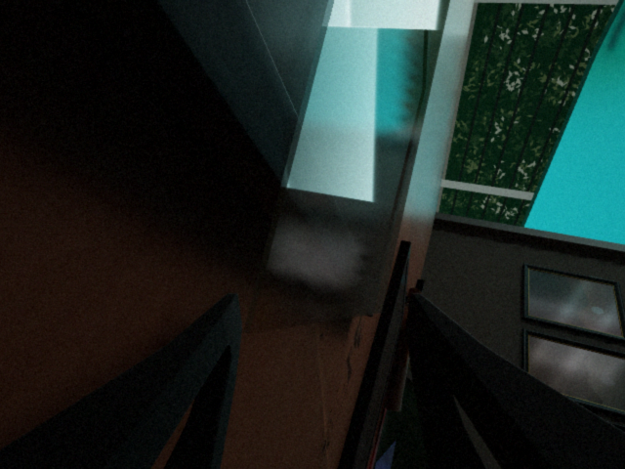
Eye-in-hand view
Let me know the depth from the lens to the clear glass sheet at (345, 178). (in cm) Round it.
Maybe 16 centimeters.
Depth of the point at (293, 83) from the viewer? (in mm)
The depth is 111 millimeters.
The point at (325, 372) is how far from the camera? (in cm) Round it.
30 centimeters, roughly.
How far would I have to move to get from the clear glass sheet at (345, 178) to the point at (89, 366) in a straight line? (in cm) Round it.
About 11 centimeters apart.
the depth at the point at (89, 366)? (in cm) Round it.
Looks like 8 centimeters.
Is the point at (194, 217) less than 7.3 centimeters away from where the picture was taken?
No.
